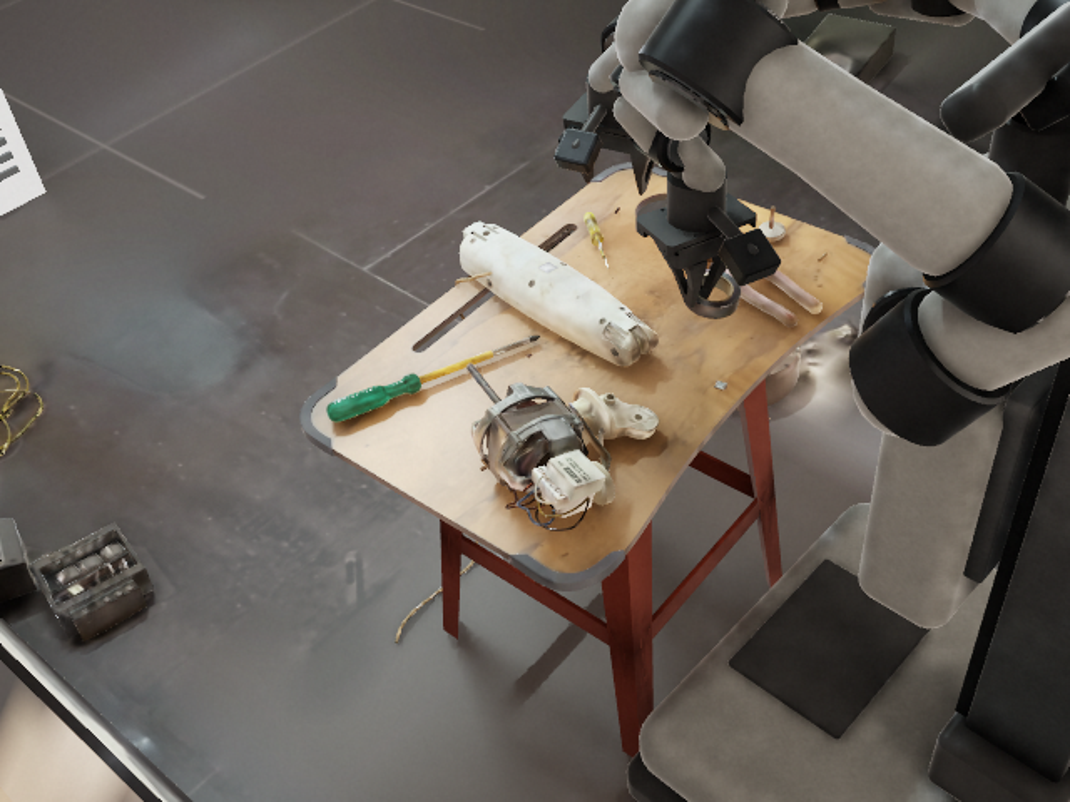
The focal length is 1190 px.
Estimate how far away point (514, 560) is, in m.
1.096
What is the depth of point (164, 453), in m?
1.969
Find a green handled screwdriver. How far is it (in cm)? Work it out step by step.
Pixel: (350, 410)
Endpoints: (327, 414), (419, 380)
Size in pixels = √((419 - 327)² + (414 - 380)²) = 98 px
Physical size ≈ 10.2 cm
Distance from the camera = focal length · physical size / size in pixels = 1190 · 10.2 / 98 = 123.9 cm
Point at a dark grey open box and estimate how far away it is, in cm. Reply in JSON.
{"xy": [102, 597], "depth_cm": 170.4}
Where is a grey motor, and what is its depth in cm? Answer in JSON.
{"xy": [554, 463], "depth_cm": 105.8}
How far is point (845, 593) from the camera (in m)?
1.422
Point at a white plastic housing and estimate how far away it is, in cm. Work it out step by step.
Pixel: (606, 333)
Endpoints: (539, 322), (573, 268)
Size in pixels = √((573 - 539)² + (322 - 268)²) = 64 px
Physical size ≈ 7.1 cm
Distance from the camera = focal length · physical size / size in pixels = 1190 · 7.1 / 64 = 132.0 cm
